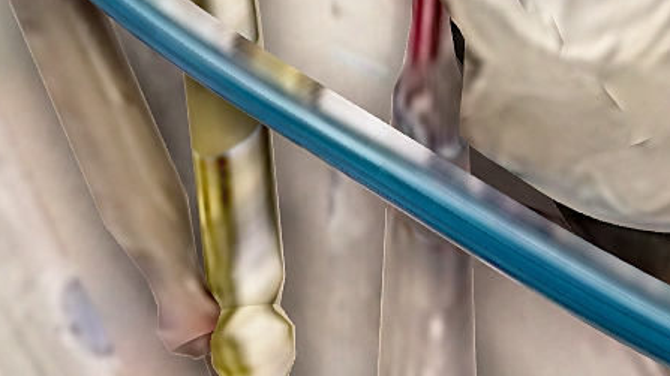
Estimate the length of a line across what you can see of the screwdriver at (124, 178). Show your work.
True size ~ 1.5 cm
Edges: (91, 193), (171, 158)
Apparent size = sqrt((171 - 91)**2 + (193 - 158)**2) = 87 px
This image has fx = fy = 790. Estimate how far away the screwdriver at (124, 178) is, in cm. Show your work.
Distance from the camera = focal length * true size / apparent size = 790 * 1.5 / 87 = 13.6 cm
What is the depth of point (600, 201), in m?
0.135
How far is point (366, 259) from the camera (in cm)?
14.6
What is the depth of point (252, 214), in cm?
13.2
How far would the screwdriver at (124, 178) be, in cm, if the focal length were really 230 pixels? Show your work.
Distance from the camera = focal length * true size / apparent size = 230 * 1.5 / 87 = 4.0 cm
